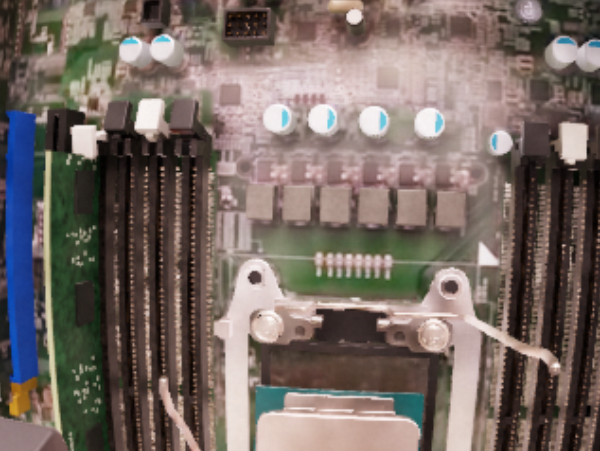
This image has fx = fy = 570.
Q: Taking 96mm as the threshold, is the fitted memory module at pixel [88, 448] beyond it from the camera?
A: Yes
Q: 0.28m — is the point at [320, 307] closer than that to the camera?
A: Yes
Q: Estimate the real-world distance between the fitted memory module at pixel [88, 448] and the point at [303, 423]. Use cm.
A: 6.9cm
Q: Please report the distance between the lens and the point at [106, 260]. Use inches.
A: 6.6in
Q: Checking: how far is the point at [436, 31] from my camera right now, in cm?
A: 15.2cm
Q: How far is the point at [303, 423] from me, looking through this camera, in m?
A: 0.143m
